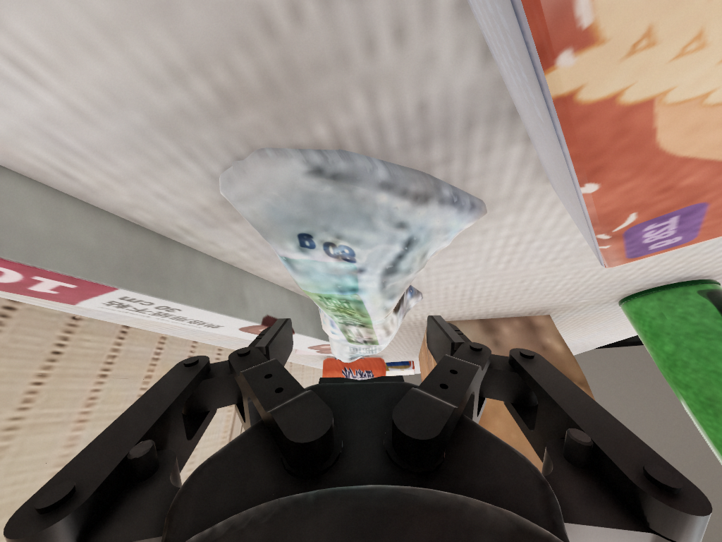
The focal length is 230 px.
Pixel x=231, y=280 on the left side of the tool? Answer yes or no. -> Yes.
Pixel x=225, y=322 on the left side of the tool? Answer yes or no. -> Yes.
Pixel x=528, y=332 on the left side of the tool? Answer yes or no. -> No.
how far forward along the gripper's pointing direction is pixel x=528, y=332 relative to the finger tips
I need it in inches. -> 4.7 inches.
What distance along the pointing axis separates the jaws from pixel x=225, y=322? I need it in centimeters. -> 0.9 centimeters.
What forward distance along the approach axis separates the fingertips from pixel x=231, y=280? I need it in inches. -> 0.5 inches.
